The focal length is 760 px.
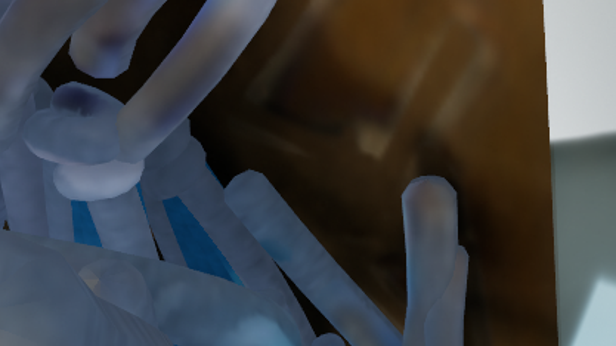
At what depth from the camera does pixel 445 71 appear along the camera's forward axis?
0.259ft

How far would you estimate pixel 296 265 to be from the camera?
0.330ft

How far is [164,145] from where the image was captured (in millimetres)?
102

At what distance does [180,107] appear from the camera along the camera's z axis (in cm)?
7.9

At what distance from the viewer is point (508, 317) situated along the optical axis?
0.099m

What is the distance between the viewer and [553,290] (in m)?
0.091

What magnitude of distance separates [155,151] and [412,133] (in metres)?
0.035

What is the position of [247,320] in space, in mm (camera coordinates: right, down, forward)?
(-5, 12, 63)

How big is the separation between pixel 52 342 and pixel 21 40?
54mm

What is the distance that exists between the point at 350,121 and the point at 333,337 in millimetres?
33

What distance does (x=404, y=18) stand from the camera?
78 millimetres

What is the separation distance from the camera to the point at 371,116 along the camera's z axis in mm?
89

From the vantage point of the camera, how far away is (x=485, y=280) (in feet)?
0.317

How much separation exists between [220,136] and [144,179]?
0.46 inches

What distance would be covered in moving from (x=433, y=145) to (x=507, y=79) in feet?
0.046

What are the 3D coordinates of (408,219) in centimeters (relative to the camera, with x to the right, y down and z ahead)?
(1.2, 0.5, 8.8)

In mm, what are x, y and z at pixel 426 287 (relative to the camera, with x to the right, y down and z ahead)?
(14, 14, 90)
